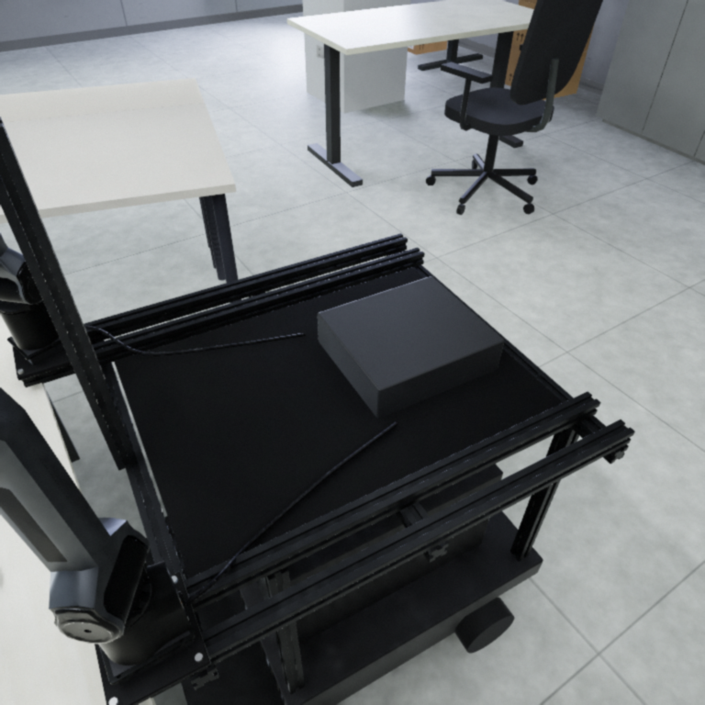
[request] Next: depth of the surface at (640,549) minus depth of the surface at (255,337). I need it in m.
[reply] 0.49 m
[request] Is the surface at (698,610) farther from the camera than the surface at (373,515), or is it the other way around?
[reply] the surface at (698,610)
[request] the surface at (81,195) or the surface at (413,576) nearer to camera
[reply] the surface at (413,576)
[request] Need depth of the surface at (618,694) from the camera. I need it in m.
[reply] 1.33 m
